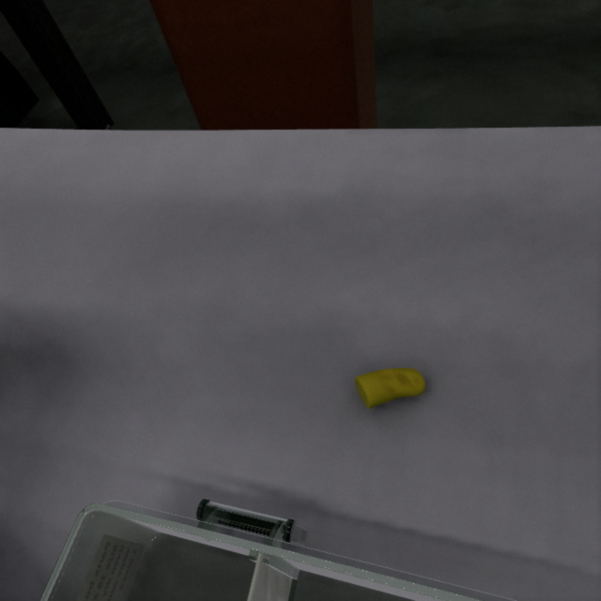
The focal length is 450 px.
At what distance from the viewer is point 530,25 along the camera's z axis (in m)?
1.43

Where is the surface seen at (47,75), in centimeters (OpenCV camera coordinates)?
(-74.5, -66.2, 132.7)

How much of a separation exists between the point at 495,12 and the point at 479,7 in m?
0.07

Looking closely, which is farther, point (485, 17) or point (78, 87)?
point (485, 17)

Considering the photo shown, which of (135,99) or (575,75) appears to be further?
(135,99)

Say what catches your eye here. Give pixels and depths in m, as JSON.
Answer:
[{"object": "yellow foam earplug", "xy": [382, 381], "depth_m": 0.155}]

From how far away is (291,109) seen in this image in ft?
1.15

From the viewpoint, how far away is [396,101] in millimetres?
1322

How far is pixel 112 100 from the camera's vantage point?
1.61 metres

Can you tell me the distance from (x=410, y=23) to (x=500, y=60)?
1.282 feet

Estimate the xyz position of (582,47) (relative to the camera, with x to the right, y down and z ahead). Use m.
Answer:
(0.825, -0.740, 1.318)

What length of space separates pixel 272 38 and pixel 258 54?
17 millimetres

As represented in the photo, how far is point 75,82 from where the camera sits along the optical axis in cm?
135.3

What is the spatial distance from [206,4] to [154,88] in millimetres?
1500

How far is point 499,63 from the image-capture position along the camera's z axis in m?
1.34

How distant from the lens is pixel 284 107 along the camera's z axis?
1.152 ft

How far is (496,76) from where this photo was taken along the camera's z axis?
131.0 centimetres

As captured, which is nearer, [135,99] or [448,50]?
[448,50]
